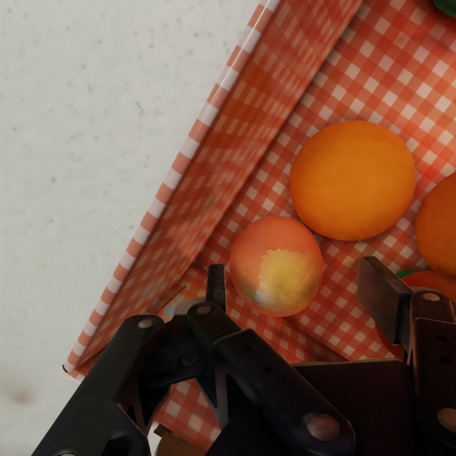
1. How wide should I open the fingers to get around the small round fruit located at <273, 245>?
4.3 centimetres
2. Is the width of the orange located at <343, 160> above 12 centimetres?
no
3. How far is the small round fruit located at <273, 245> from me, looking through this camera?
15.5 centimetres
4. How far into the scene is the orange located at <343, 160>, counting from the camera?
15.1 centimetres
